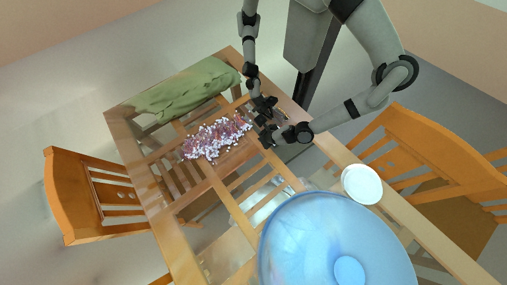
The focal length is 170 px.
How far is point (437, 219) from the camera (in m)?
0.946
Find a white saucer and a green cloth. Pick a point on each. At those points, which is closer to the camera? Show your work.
White saucer: at (361, 181), depth ≈ 70.8 cm
Green cloth: at (193, 79), depth ≈ 99.2 cm
Comparison: 70.8 < 99.2
Answer: white saucer
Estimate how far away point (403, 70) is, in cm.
40.3
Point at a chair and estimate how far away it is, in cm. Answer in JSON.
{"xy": [83, 217], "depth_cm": 51.1}
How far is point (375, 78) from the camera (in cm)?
45.3
